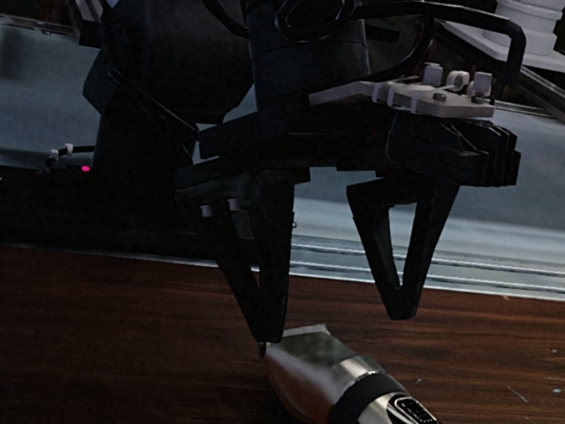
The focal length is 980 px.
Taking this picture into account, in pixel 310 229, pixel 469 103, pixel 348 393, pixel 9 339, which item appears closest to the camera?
pixel 469 103

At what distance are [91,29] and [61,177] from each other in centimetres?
46.7

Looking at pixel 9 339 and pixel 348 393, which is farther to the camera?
pixel 9 339

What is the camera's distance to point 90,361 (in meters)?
0.490

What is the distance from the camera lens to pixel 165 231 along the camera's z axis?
0.620 meters

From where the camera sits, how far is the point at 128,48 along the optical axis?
1.820 feet

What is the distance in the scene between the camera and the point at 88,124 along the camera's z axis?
814 millimetres

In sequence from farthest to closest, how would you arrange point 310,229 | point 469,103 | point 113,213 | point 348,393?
point 310,229 > point 113,213 > point 348,393 > point 469,103

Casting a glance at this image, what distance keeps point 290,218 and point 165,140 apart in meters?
0.194

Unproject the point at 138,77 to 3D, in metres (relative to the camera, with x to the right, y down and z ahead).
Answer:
(-0.082, -0.077, 0.559)

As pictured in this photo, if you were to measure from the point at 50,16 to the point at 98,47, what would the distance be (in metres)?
0.504

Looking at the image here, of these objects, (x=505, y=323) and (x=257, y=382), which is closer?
(x=257, y=382)

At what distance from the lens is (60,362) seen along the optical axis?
0.482 m

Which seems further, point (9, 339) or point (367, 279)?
point (367, 279)

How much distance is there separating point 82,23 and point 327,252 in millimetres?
462

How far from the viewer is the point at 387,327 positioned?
23.90 inches

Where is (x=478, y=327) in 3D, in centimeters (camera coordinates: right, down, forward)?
(12.8, 7.5, 64.2)

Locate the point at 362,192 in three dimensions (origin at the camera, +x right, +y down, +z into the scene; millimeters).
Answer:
(42, -10, 521)

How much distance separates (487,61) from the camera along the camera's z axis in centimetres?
150.5

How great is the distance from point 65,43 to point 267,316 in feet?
2.206

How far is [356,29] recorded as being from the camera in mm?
465

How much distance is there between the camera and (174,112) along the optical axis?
1.989 feet

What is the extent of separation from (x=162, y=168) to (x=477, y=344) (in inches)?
8.92
